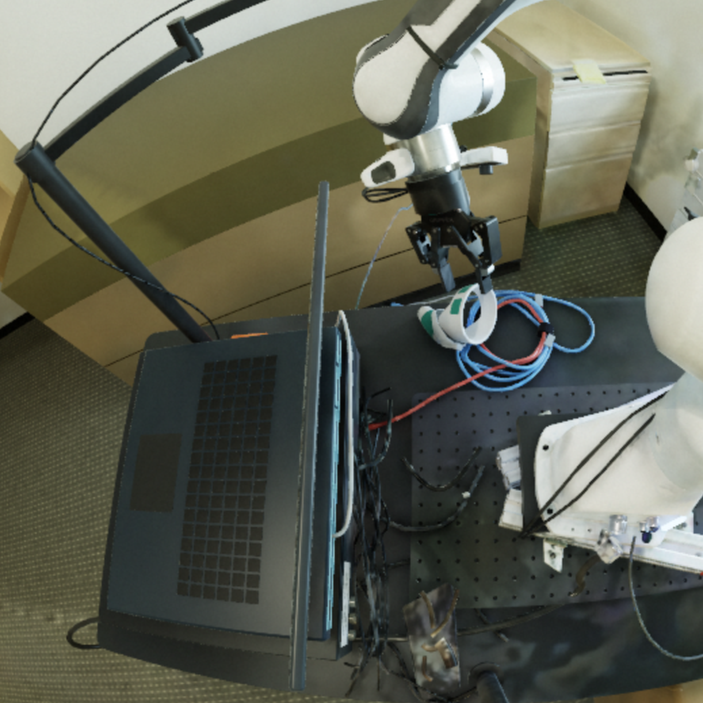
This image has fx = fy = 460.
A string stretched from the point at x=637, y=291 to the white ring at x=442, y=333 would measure 1181 mm.
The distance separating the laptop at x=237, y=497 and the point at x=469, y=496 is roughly 301 mm.
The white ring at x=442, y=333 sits 664 mm from the camera.
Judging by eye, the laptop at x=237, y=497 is 527 mm from the camera.
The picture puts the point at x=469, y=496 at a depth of 578 mm.
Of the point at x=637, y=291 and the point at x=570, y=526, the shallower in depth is the point at x=570, y=526.
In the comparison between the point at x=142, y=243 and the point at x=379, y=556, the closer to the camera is the point at x=379, y=556.
